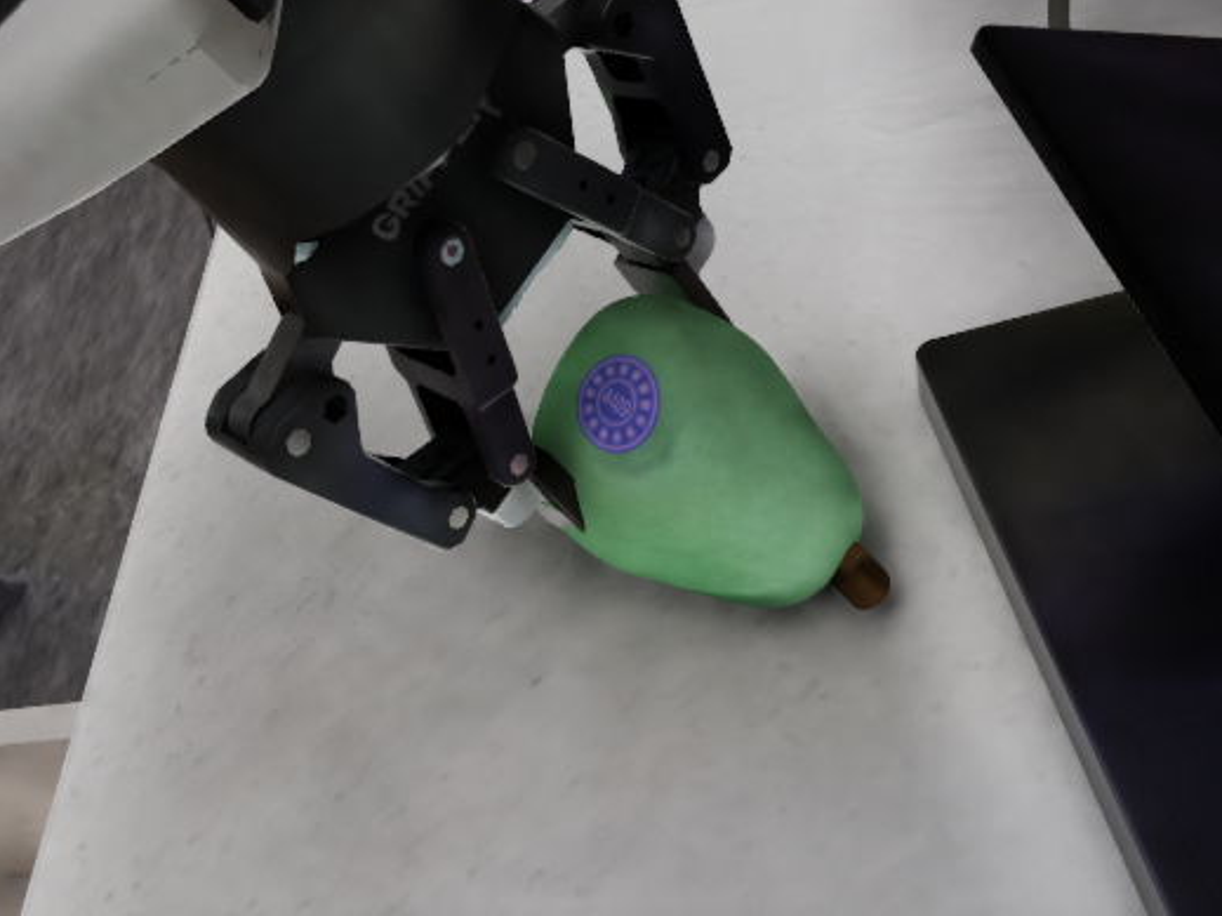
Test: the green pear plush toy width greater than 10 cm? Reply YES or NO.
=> NO.
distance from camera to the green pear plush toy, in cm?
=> 31.2 cm.
